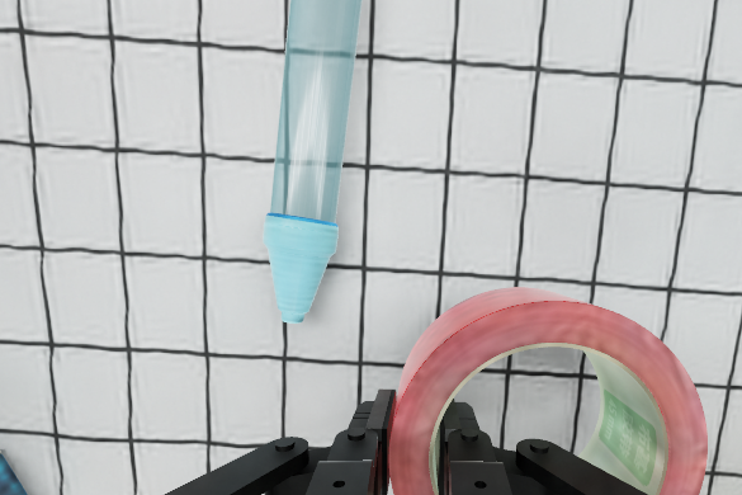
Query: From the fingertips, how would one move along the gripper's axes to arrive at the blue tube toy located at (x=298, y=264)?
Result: Approximately 0.048 m to the left, 0.058 m up and 0.020 m forward.
